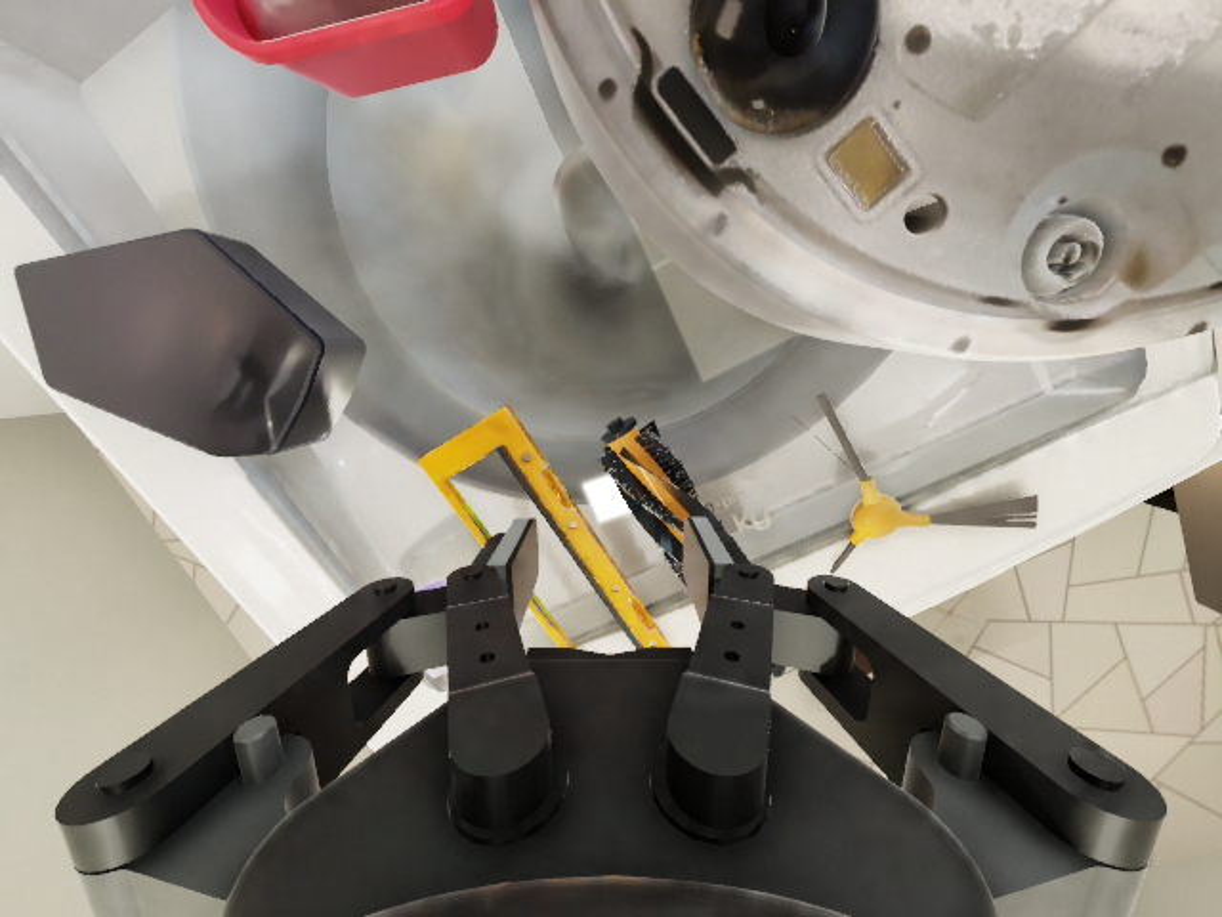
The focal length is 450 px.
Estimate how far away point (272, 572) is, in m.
0.285
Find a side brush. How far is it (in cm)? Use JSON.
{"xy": [875, 505], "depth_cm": 24.7}
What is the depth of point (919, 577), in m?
0.268
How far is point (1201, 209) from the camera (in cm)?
13.0
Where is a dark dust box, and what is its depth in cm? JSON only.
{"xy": [186, 312], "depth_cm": 20.2}
